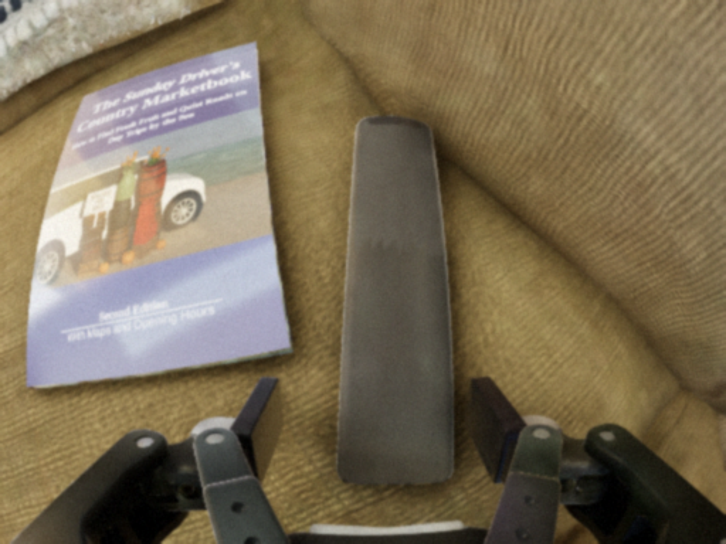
depth of the purple book near x=115, y=271 Around 15 cm.
Which has more distance from the camera: the spot at pixel x=492, y=228 or the spot at pixel x=723, y=180? That would be the spot at pixel x=492, y=228.
checking depth order, the spot at pixel x=97, y=451 or the spot at pixel x=553, y=462 nearer the camera? It's the spot at pixel x=553, y=462.
How long would a straight line from the spot at pixel x=723, y=180 to the spot at pixel x=288, y=446 be? 19 cm or so.
Calculate the distance from the purple book near x=115, y=271 to the spot at pixel x=574, y=444. About 20 cm, straight-line.
Is the gap between the camera and the black remote control near x=410, y=429 smaller than 20 cm? True or false? True
